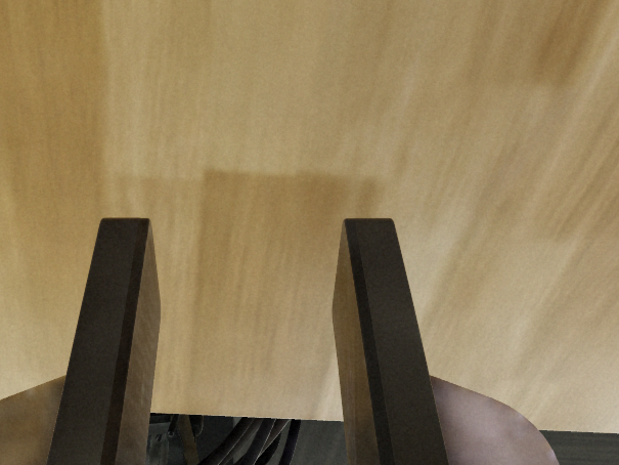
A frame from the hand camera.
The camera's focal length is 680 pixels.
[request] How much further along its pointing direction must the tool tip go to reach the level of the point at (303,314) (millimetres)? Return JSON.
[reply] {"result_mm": 77}
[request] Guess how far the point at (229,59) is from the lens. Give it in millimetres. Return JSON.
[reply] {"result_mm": 168}
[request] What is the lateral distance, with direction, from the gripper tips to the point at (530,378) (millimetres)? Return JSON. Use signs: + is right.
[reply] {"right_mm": 108}
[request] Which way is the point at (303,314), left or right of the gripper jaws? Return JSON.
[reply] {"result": "right"}
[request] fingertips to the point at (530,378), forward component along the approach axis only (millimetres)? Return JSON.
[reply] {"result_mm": 78}
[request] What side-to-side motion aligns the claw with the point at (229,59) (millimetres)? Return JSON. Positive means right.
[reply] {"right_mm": -4}
